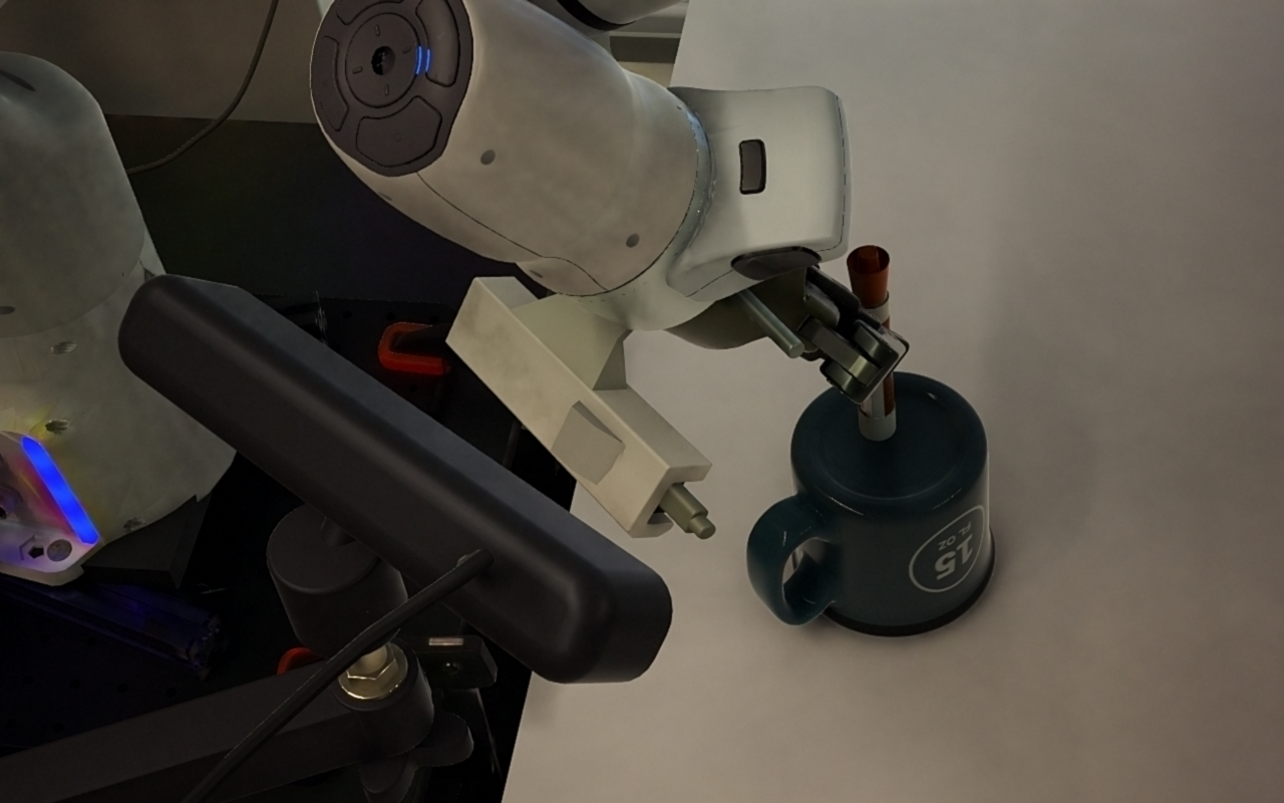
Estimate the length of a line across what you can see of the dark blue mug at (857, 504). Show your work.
Real span ≈ 10.5 cm
Edges: (773, 504), (988, 504)
Span in the image = 988 − 773 = 215 px
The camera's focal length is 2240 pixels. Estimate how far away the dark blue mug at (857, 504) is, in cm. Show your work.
Distance = focal length × real span / span in the image = 2240 × 10.5 / 215 = 109.4 cm
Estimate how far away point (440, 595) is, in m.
0.495
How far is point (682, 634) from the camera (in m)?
1.131
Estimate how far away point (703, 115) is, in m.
0.847
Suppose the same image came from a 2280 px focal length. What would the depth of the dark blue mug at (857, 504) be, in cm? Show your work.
Distance = focal length × real span / span in the image = 2280 × 10.5 / 215 = 111.3 cm
